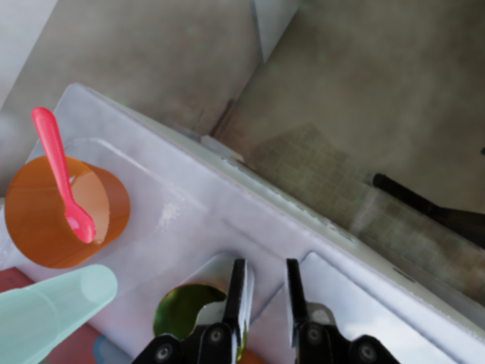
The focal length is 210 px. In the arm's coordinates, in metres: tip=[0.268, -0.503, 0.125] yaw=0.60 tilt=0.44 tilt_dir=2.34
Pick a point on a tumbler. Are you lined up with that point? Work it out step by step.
Tumbler: pixel (45, 311)
Spot straight below the gripper: (273, 228)
Offset right in the picture ~ -0.192 m
Offset up in the picture ~ -0.058 m
Picture right, in the arm's axes = (cos(yaw), sin(yaw)) = (cos(0.60), sin(0.60)) = (0.825, 0.565)
Picture up, in the arm's axes = (-sin(yaw), cos(yaw)) = (-0.565, 0.825)
Move = offset right * picture right + offset up * picture up = -0.192 * (0.825, 0.565) + (-0.058) * (-0.565, 0.825) = (-0.126, -0.156) m
Target = tip + move = (0.268, -0.503) + (-0.126, -0.156) = (0.142, -0.659) m
Distance to move = sqrt((-0.126)**2 + (-0.156)**2) = 0.201 m
Lined up (within 0.02 m)? 0.201 >= 0.02, so no
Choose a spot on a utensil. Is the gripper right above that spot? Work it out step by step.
Utensil: pixel (73, 216)
Spot straight below the gripper: (273, 228)
Offset right in the picture ~ -0.236 m
Offset up in the picture ~ 0.014 m
Picture right, in the arm's axes = (cos(yaw), sin(yaw)) = (cos(0.60), sin(0.60)) = (0.825, 0.565)
Picture up, in the arm's axes = (-sin(yaw), cos(yaw)) = (-0.565, 0.825)
Move = offset right * picture right + offset up * picture up = -0.236 * (0.825, 0.565) + 0.014 * (-0.565, 0.825) = (-0.203, -0.122) m
Target = tip + move = (0.268, -0.503) + (-0.203, -0.122) = (0.065, -0.625) m
Distance to move = sqrt((-0.203)**2 + (-0.122)**2) = 0.237 m
Lined up (within 0.02 m)? 0.237 >= 0.02, so no
